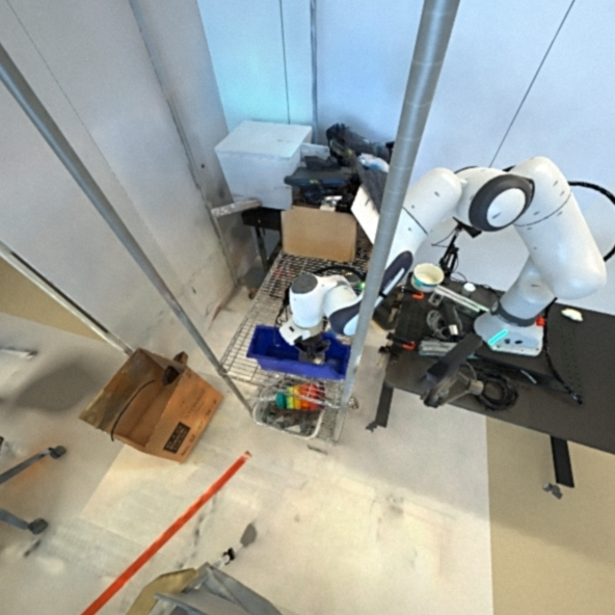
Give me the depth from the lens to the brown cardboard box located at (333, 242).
Approx. 1341 mm

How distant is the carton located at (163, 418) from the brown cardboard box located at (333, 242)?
Approx. 1173 mm

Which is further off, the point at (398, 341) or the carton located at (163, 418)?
The carton located at (163, 418)

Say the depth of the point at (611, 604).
Approx. 947 mm

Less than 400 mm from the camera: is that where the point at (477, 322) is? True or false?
False

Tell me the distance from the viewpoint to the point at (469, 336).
Approx. 667 mm

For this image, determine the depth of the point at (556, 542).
Approx. 1093 mm

